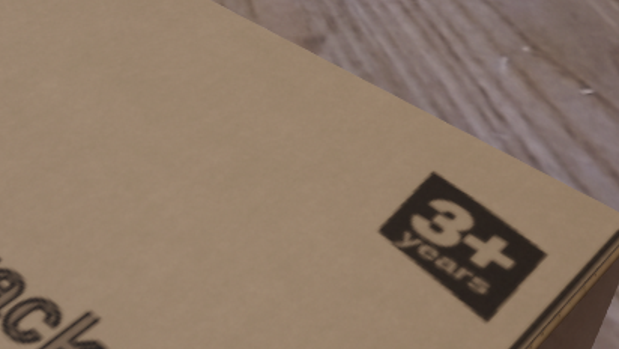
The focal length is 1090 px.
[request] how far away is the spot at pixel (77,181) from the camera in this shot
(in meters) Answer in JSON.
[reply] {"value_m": 0.162}
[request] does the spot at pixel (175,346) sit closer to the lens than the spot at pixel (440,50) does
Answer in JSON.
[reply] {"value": true}
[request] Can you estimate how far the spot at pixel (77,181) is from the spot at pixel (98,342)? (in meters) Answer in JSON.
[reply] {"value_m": 0.031}
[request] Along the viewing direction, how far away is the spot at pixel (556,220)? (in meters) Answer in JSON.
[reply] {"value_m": 0.167}
